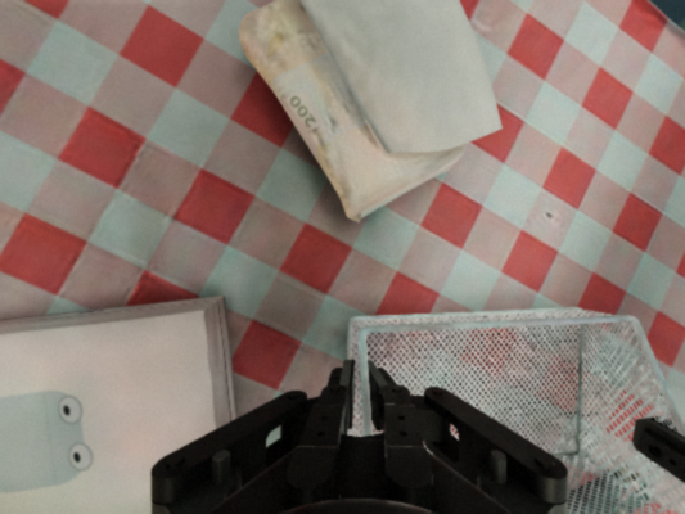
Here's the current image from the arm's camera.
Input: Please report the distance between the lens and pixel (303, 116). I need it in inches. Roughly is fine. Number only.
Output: 7
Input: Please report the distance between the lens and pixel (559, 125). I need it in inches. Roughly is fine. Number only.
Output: 9
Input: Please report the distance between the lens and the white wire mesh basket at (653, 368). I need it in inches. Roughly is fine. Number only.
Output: 6
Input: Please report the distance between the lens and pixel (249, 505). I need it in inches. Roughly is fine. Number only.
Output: 3
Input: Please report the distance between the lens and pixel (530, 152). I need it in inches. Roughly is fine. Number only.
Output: 9
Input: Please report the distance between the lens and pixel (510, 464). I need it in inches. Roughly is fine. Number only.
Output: 3
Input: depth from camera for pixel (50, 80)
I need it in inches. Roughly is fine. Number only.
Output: 8
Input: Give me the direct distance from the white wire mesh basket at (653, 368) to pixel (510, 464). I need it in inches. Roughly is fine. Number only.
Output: 7
